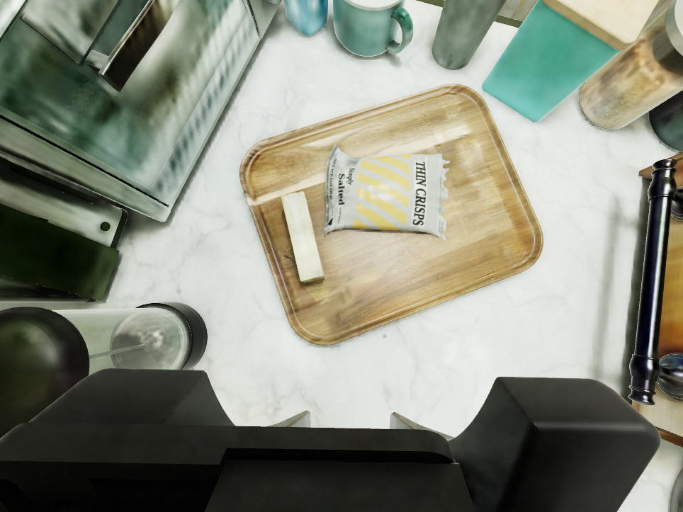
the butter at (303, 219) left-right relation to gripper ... left
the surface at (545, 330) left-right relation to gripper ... right
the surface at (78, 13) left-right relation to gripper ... left
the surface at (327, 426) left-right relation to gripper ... left
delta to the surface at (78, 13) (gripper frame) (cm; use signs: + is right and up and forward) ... -22.2, 23.8, 18.0
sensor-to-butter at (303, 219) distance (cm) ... 36.0
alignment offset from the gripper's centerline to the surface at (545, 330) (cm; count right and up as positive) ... 28.7, -10.9
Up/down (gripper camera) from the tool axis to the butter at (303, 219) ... up
